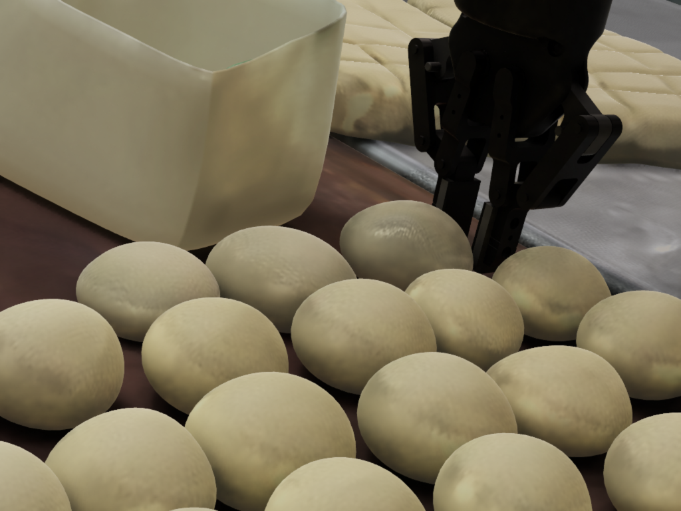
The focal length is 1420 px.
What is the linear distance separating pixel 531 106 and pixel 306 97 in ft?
0.360

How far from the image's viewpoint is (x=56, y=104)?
699mm

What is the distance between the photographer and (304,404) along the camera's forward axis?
48.9 centimetres

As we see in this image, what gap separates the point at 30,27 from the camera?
69.9 cm

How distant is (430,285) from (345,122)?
29.5 cm

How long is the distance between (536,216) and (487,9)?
19.1cm

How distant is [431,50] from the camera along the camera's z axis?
2.426 feet

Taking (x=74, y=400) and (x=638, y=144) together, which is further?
(x=638, y=144)

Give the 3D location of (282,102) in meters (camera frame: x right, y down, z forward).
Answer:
(-0.028, -0.074, 0.687)

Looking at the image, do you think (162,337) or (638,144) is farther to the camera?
(638,144)

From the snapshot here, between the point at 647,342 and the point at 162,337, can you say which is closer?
the point at 162,337

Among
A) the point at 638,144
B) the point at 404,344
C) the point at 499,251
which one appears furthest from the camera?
the point at 638,144

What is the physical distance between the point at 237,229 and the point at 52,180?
9.7 cm

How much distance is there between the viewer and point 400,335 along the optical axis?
578 mm

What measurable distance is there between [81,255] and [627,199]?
366mm

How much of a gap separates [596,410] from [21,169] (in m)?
0.330

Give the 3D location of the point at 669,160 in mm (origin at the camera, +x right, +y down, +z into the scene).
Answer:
(221, -64, 956)

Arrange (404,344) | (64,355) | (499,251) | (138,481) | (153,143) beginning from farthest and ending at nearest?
(499,251) > (153,143) > (404,344) > (64,355) > (138,481)

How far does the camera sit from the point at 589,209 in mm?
851

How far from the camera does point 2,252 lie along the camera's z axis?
26.21 inches

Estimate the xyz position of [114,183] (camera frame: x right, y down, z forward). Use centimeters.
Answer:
(-10.9, -3.5, 68.7)

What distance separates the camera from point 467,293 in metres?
0.616

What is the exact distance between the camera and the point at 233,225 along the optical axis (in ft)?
2.296
